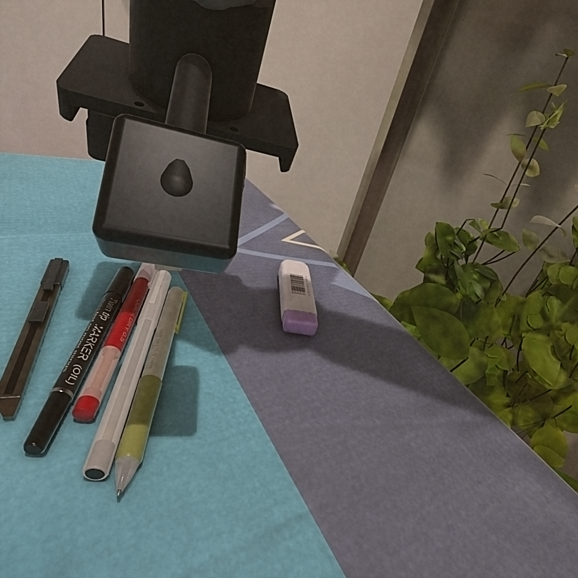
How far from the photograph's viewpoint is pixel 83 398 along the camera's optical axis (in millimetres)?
177

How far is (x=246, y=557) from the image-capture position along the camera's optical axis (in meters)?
0.148

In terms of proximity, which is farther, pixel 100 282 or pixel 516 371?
pixel 516 371

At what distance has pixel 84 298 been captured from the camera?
24.9 centimetres

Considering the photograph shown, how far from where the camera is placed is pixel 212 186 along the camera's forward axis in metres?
0.119

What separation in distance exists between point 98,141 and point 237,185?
8.2cm

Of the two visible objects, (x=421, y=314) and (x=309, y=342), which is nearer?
(x=309, y=342)

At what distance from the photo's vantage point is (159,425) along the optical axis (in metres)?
0.186

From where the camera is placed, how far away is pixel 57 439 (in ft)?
0.553

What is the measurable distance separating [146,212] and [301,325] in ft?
0.556

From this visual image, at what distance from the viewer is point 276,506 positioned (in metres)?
0.167

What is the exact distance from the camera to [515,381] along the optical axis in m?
0.545

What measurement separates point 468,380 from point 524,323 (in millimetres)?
196

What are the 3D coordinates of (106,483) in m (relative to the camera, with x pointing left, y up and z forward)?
(0.076, -0.081, 0.158)

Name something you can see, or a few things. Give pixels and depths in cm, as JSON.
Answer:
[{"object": "red gel pen", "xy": [114, 347], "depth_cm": 20.7}, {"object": "black marker", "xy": [93, 334], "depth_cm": 21.0}, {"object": "white green pen", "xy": [129, 440], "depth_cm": 16.3}, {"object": "potted plant", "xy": [549, 319], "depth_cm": 53.3}, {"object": "slim utility knife", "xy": [29, 341], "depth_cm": 20.3}]

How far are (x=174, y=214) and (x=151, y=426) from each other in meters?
0.119

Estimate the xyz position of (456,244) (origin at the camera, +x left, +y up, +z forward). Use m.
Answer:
(-0.225, 0.059, 0.508)

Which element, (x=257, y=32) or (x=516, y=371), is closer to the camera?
(x=257, y=32)
